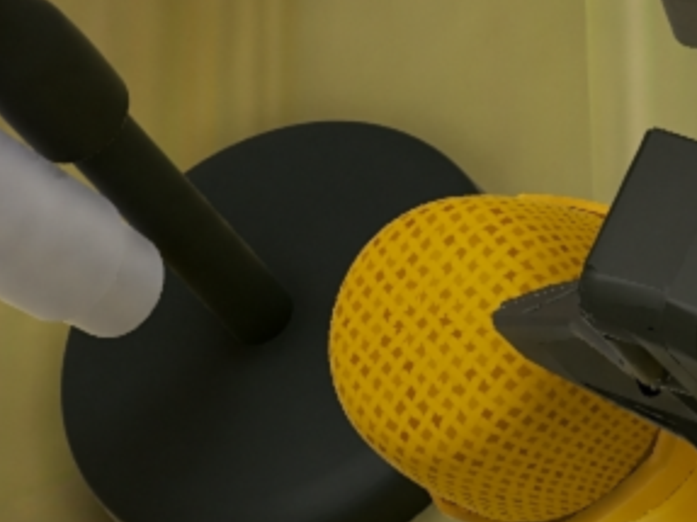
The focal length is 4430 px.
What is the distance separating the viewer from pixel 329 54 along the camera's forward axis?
42.26 inches

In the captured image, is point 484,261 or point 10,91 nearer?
point 484,261

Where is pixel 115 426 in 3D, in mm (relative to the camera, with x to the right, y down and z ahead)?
(-54, 38, 1020)

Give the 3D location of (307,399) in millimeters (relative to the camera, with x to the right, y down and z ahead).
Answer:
(-9, 31, 997)

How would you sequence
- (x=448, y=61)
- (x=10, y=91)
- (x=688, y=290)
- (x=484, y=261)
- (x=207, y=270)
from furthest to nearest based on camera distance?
(x=448, y=61)
(x=207, y=270)
(x=10, y=91)
(x=484, y=261)
(x=688, y=290)

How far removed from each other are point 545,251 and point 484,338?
0.015 meters

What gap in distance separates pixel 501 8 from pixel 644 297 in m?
0.618

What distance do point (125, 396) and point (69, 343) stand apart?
2.7 centimetres

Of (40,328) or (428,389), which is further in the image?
(40,328)

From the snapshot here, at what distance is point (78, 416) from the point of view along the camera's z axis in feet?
3.374

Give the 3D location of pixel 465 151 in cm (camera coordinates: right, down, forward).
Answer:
(2.7, -2.6, 104.0)

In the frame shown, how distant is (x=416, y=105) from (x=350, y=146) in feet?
0.093

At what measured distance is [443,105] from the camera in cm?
105.0

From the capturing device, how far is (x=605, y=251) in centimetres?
44.7

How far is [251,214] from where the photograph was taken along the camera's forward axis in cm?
103.2

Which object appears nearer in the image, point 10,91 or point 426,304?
point 426,304

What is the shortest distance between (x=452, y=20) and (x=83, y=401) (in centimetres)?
12.9

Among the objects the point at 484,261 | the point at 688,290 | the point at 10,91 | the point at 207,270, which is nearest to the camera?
the point at 688,290

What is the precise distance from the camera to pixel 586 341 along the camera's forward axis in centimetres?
51.8

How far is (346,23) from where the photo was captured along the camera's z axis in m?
1.076

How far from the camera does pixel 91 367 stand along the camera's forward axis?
103.3cm

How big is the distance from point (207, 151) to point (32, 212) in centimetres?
15.6

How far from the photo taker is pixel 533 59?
1.045m
